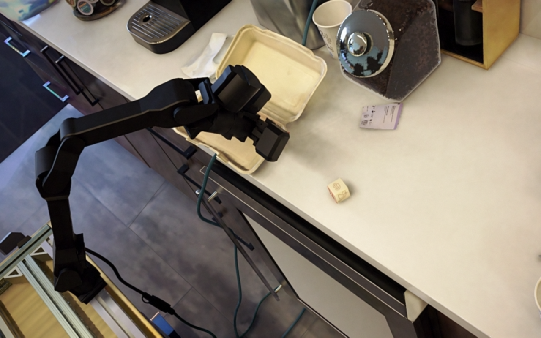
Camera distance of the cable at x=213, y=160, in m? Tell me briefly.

About 1.27 m from the camera.

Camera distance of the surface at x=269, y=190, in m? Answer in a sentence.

Its depth is about 1.19 m.

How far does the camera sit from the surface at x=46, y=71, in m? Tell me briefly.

Roughly 2.52 m.

